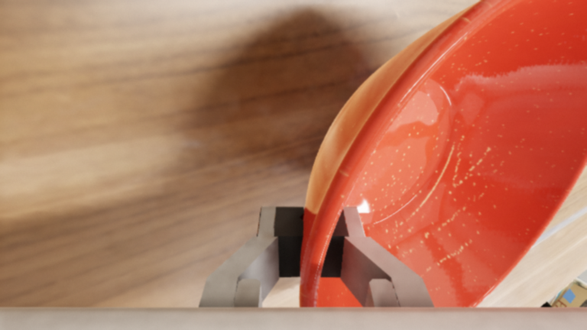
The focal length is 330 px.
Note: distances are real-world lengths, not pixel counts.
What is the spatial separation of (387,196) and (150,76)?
12.9 centimetres

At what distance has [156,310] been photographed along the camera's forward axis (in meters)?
0.067

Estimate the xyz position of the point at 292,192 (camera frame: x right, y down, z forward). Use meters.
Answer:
(-0.001, 0.015, 0.180)

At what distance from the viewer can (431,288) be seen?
0.587 feet

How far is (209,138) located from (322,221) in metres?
0.078

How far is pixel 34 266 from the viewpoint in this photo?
12.7 centimetres

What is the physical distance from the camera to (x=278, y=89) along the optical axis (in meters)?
0.148

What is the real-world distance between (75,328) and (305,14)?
0.130m

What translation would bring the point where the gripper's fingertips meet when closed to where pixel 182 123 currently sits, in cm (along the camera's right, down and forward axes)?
(-5.0, -3.6, 1.3)

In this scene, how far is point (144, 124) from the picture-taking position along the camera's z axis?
0.411 ft

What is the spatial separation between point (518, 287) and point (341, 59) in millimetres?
549

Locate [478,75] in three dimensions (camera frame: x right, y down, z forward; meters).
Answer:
(0.086, -0.042, 0.153)

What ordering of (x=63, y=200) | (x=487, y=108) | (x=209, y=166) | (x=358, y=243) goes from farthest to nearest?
(x=487, y=108) → (x=209, y=166) → (x=63, y=200) → (x=358, y=243)

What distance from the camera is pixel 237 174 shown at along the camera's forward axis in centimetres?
15.7

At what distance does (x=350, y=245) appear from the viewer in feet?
0.316

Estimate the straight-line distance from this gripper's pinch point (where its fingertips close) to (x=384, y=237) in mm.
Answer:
82

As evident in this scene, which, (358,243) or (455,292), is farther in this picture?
(455,292)

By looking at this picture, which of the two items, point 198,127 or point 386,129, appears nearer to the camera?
point 386,129

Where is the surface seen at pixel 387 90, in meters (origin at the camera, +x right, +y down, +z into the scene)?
(0.022, -0.017, 0.077)

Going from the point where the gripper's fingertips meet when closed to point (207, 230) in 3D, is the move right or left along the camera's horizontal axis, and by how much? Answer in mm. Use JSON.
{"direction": "left", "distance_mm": 47}

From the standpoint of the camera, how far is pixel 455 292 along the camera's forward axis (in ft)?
0.586

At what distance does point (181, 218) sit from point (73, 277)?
48 millimetres

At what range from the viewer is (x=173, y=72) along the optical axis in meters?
0.122

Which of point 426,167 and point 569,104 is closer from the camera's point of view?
point 569,104

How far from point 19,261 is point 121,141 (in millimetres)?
59

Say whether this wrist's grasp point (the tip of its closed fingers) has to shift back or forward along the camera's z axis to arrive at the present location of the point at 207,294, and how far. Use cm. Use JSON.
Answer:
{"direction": "back", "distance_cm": 4.1}

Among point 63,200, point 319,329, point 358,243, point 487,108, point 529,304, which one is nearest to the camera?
point 319,329
